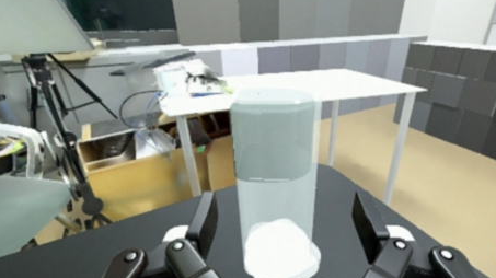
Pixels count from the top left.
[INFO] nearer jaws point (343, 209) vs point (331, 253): point (331, 253)
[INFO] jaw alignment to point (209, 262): left by 8.7 cm, then down by 16.4 cm
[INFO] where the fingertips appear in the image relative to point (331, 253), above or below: above
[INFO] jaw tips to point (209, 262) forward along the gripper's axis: 7.4 cm
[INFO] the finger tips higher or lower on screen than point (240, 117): lower
